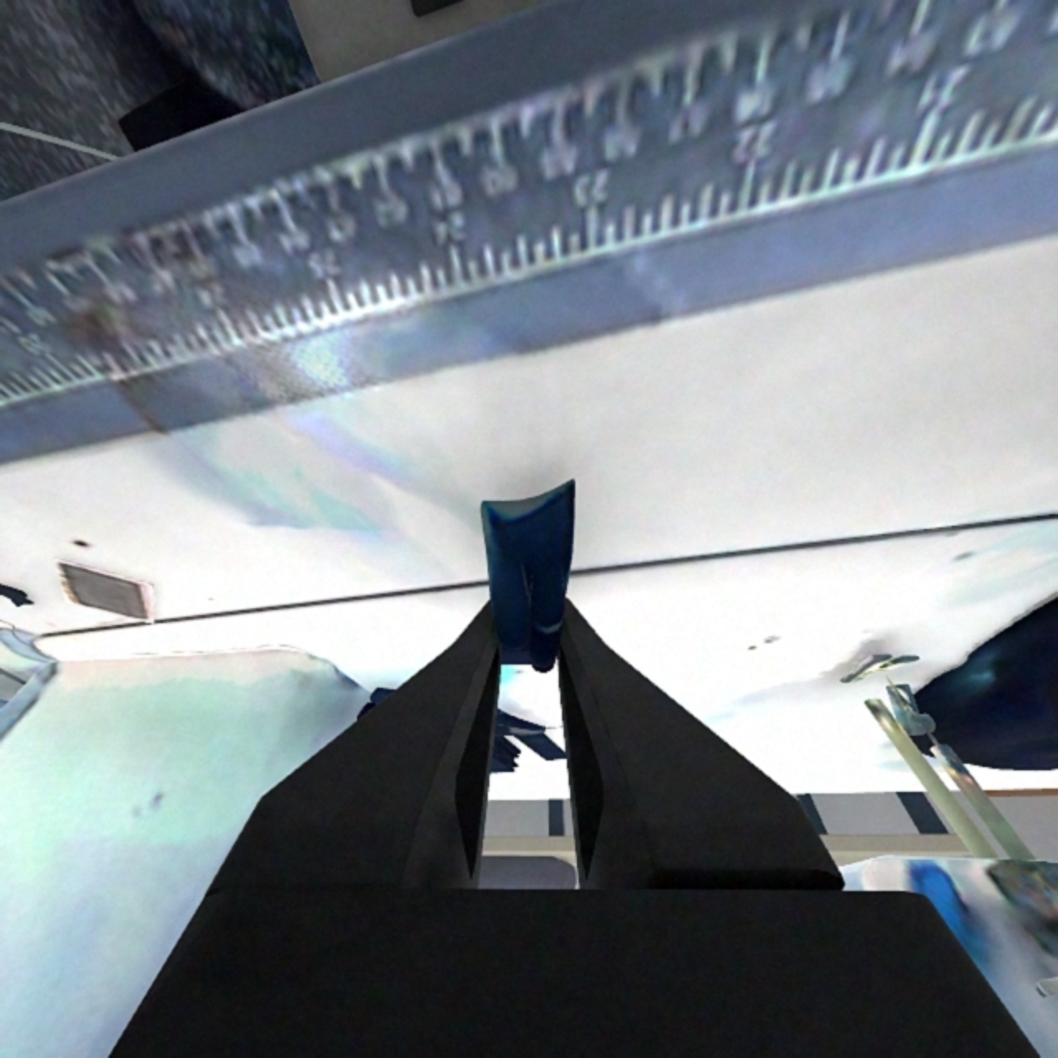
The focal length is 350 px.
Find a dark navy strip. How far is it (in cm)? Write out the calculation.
Position in the image: (534, 625)
Edges: (488, 576), (568, 576)
Apparent size = 568 - 488 = 80 px
Real size ≈ 2.2 cm
Depth = focal length * real size / apparent size = 350 * 2.2 / 80 = 9.6 cm
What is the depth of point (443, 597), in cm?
14.8
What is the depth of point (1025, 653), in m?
0.167
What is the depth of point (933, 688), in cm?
19.7
